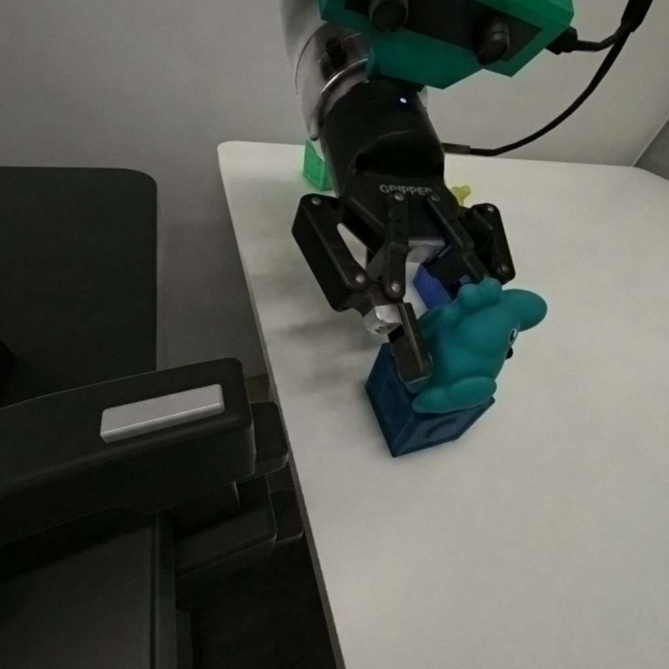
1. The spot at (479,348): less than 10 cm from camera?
nope
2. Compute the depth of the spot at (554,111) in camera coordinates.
65.7 cm
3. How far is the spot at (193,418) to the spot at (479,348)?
12.3 cm
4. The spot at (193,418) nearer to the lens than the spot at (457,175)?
yep
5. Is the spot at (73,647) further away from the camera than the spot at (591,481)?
nope
